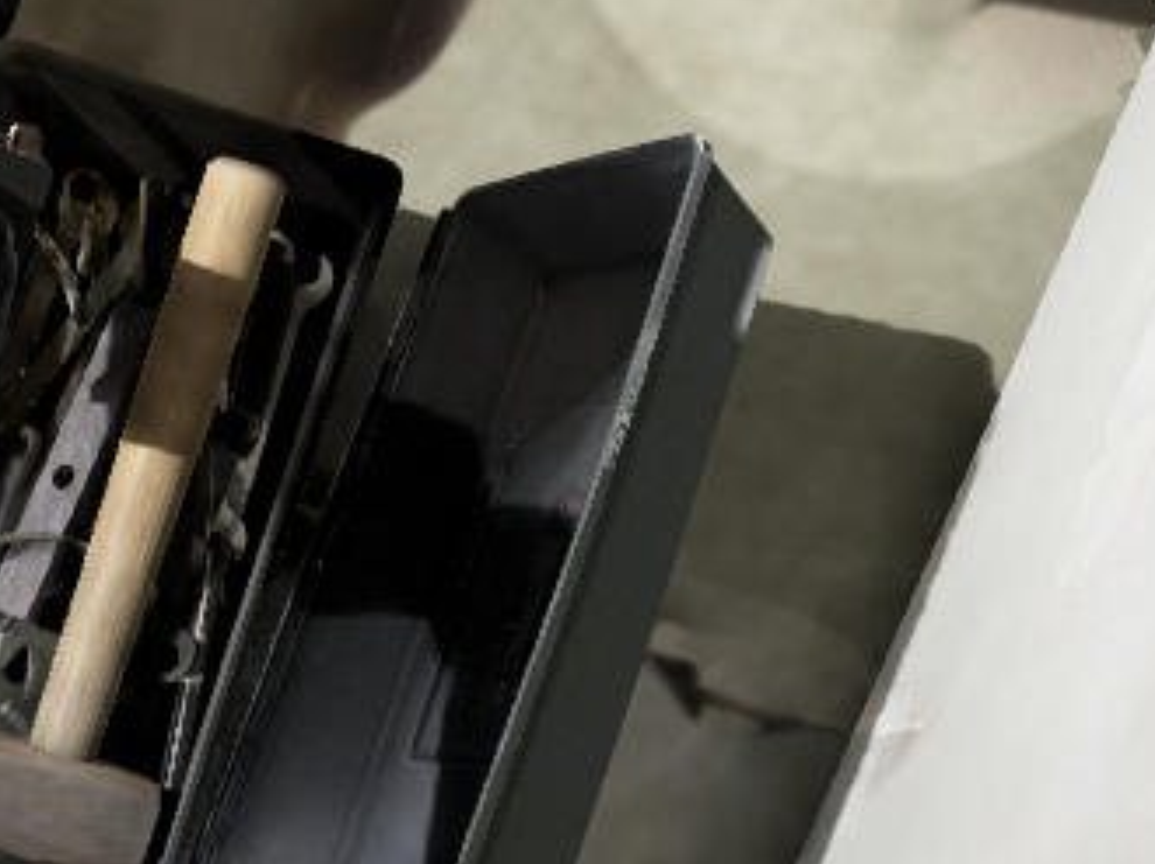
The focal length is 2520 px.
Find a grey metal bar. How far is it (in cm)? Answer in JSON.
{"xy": [89, 435], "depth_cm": 107.0}
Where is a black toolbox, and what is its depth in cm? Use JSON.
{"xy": [607, 299], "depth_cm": 101.2}
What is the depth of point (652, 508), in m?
0.898
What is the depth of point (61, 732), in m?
1.034
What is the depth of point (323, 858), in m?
1.028
